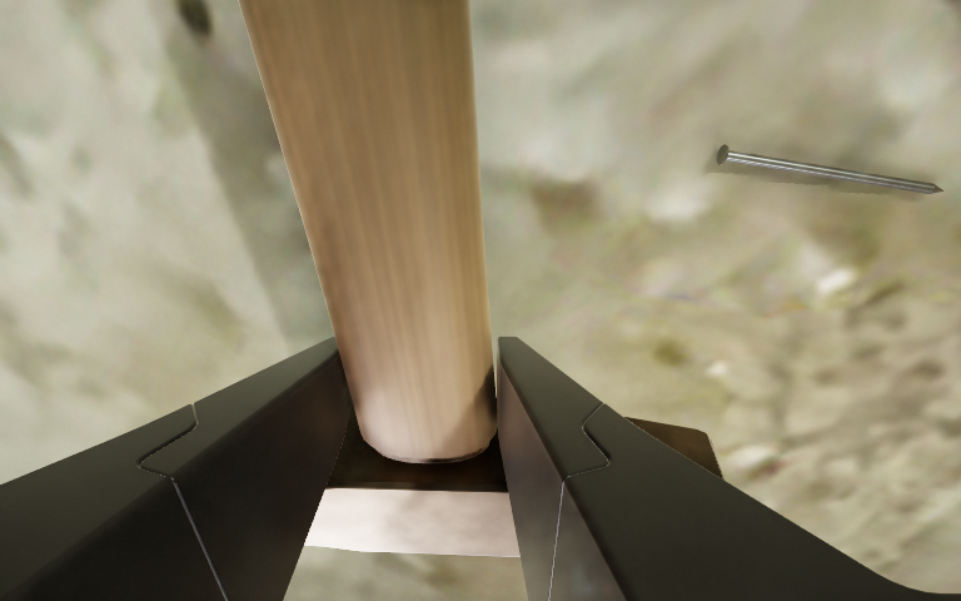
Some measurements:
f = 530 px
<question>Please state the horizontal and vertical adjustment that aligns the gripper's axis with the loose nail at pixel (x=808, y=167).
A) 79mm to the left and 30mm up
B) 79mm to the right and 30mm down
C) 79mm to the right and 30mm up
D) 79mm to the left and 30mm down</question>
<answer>C</answer>
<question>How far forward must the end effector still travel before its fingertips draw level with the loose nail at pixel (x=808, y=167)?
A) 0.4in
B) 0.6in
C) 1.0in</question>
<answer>C</answer>
